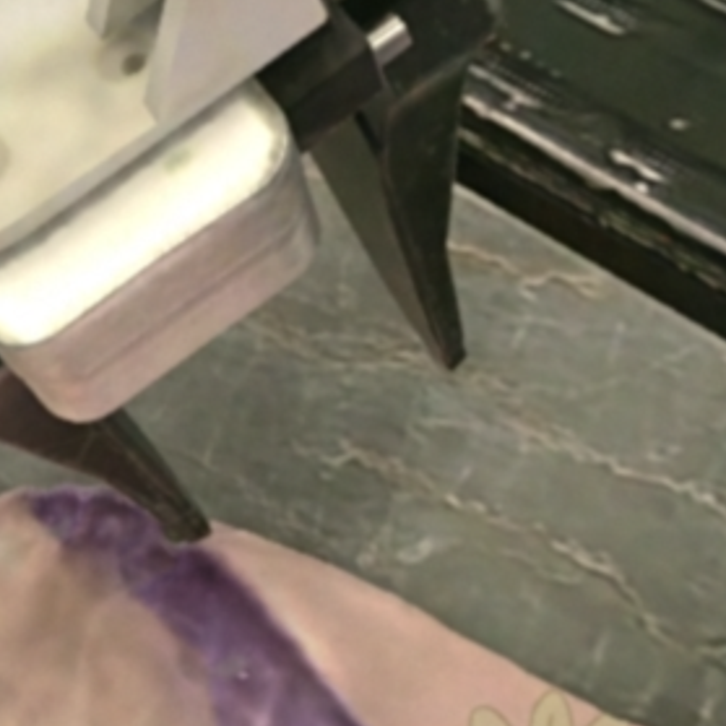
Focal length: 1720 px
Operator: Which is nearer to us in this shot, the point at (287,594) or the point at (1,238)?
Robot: point at (1,238)
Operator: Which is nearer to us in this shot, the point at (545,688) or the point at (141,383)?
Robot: point at (141,383)
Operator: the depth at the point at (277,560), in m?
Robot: 0.41
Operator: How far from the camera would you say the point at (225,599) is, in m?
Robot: 0.41
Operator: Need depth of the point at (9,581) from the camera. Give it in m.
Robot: 0.43
